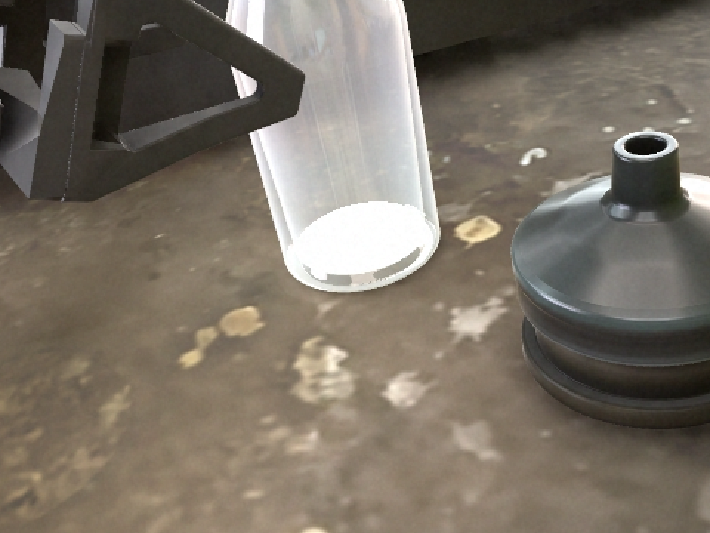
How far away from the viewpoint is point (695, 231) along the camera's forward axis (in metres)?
0.269

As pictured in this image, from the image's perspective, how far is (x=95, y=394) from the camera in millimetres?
353

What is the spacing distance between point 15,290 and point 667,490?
11.91 inches

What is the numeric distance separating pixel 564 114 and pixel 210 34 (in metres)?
0.260

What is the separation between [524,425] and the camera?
0.299 metres

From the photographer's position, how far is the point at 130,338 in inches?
14.95

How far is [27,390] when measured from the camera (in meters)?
0.363

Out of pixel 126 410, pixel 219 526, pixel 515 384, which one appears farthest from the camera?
pixel 126 410

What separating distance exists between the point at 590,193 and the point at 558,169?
13.5cm

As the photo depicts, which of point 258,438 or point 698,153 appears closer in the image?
point 258,438

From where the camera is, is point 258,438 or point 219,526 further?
point 258,438

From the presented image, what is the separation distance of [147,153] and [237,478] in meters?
0.113

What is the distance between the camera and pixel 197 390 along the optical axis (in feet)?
1.129

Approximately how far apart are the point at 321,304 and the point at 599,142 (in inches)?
6.43

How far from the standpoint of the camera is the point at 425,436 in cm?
30.3

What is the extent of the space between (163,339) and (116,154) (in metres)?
0.140

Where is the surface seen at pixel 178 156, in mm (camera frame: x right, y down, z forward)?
(-52, -32, 267)

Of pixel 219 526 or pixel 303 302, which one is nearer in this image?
pixel 219 526

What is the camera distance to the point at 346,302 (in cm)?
37.2

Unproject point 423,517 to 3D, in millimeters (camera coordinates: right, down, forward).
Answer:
(21, 75, 276)

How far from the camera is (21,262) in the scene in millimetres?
450

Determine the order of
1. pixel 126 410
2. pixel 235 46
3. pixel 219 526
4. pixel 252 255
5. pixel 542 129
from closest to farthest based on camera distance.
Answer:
pixel 235 46 < pixel 219 526 < pixel 126 410 < pixel 252 255 < pixel 542 129

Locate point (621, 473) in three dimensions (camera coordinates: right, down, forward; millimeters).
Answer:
(79, 61, 276)
